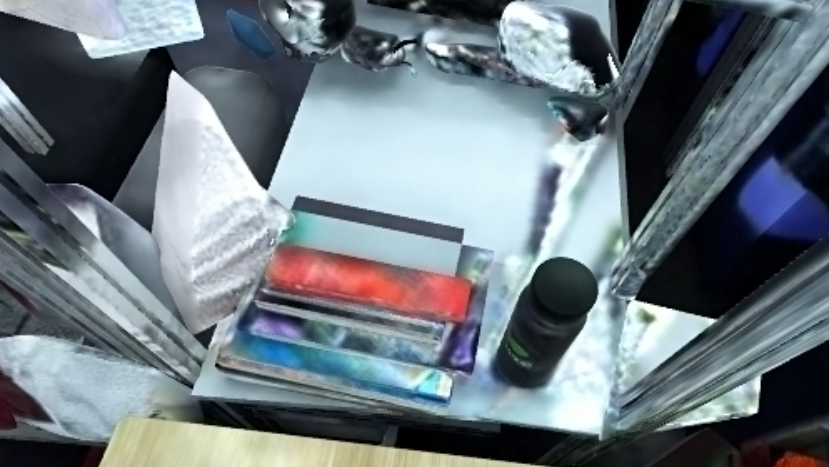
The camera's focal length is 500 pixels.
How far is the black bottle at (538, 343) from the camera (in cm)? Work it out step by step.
True span ≈ 7.4 cm
Edges: (507, 325), (561, 357)
Span in pixels = √((561 − 507)² + (357 − 325)²) = 63 px
Distance from the camera = focal length × true span ÷ span in pixels = 500 × 7.4 ÷ 63 = 58.7 cm
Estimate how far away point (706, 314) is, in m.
1.574
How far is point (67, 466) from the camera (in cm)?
120.7
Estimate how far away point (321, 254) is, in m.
0.549
